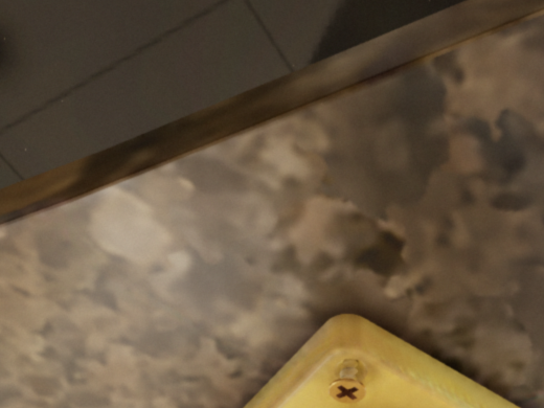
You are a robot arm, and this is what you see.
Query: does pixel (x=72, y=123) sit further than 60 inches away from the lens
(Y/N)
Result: N
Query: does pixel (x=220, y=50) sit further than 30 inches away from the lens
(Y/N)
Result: Y
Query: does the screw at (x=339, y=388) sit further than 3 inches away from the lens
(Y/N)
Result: Y
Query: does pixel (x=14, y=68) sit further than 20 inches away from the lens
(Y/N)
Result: Y
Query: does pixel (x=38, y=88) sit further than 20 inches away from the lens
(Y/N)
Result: Y
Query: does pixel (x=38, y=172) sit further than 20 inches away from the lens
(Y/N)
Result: Y
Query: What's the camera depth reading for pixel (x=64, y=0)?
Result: 41.9 inches
